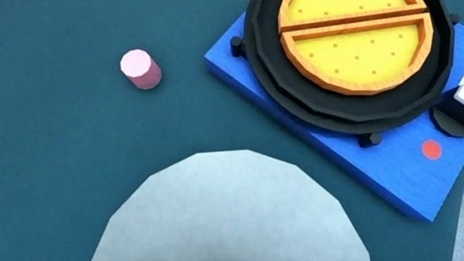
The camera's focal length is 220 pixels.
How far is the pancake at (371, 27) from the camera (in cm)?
15.7
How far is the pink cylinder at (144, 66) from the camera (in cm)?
17.6
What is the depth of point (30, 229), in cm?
17.4
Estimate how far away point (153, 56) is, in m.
0.208
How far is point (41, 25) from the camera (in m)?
0.215
